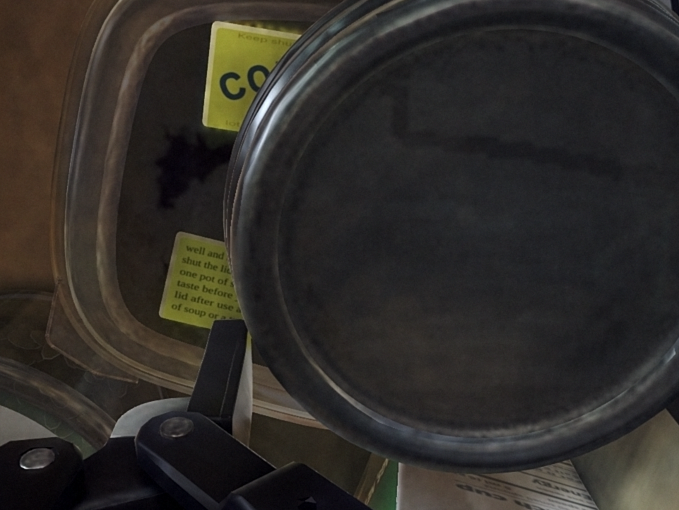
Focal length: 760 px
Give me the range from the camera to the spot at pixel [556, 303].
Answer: I'd say 0.126 m.
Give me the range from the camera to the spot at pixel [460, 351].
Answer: I'd say 0.129 m.
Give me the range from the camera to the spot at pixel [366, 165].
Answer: I'd say 0.116 m.
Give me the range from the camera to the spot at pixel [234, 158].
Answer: I'd say 0.125 m.
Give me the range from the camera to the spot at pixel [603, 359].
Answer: I'd say 0.130 m.
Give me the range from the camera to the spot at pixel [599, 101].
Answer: I'd say 0.113 m.
